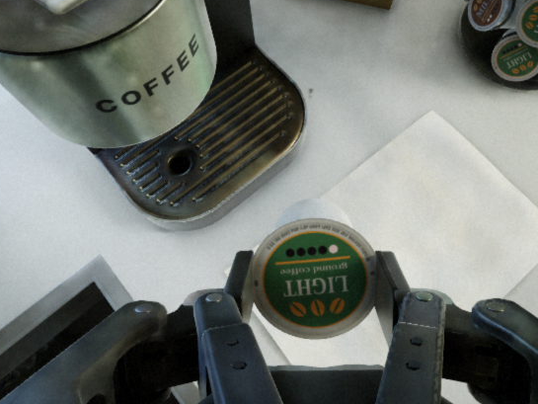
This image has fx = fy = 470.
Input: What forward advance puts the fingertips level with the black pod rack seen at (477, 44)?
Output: Moving straight along its axis, the tool tip reaches the level of the black pod rack seen at (477, 44) after 37.5 cm.
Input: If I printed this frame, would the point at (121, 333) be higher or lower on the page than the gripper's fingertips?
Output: In the frame, the point at (121, 333) appears lower than the gripper's fingertips.
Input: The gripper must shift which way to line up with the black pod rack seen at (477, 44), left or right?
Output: The side of the gripper that the black pod rack seen at (477, 44) is on is the right.
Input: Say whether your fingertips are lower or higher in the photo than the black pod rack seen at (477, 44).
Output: In the photo, the fingertips appear lower than the black pod rack seen at (477, 44).
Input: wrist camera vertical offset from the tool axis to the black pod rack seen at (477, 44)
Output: According to the wrist camera, the black pod rack seen at (477, 44) sits relative to the claw's center line at 10.3 cm up.
